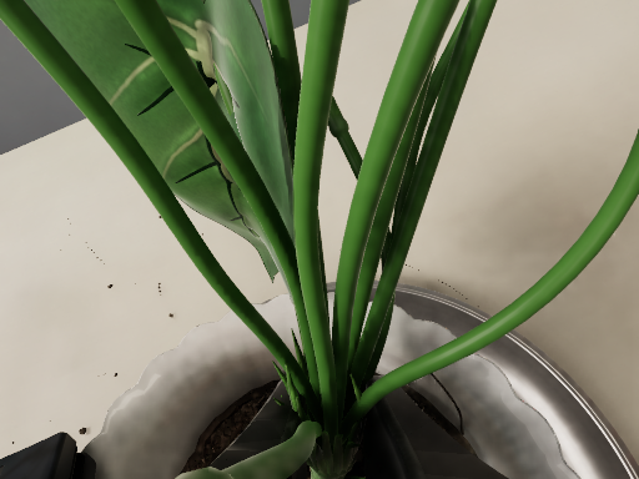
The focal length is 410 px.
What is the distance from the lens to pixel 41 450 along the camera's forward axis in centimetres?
9.8

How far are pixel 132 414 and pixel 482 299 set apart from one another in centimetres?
15.0

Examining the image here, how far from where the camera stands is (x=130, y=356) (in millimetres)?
217

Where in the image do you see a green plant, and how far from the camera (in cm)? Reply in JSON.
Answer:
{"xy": [197, 65], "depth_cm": 7.6}

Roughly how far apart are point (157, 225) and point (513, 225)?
206 mm

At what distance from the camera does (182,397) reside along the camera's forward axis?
120 millimetres

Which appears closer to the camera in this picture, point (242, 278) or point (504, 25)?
point (242, 278)

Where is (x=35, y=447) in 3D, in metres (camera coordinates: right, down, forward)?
(-0.069, 0.051, 0.100)

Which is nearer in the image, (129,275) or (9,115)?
(129,275)

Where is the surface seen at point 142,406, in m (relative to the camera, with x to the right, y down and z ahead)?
(-0.049, 0.046, 0.113)

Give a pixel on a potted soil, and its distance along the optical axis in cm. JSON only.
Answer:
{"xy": [258, 392], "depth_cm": 13.6}

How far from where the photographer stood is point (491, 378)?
3.72 inches

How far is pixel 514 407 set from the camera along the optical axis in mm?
91

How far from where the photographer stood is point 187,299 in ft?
0.741

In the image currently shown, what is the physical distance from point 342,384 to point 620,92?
24.4 centimetres

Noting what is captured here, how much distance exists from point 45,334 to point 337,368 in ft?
0.750

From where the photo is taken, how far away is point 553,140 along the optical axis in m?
0.222

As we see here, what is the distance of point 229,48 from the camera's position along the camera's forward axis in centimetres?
6.1
